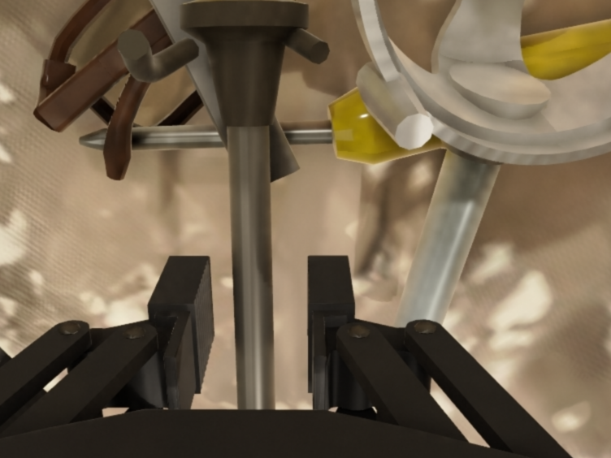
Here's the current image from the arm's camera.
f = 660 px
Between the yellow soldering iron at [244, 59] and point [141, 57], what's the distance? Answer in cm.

3.0 cm

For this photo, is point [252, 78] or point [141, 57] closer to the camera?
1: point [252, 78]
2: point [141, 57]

2

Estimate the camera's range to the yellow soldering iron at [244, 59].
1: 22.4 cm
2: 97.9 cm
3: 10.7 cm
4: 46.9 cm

3

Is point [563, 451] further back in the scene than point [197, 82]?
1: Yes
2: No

2

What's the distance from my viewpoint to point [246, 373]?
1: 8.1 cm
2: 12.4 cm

2

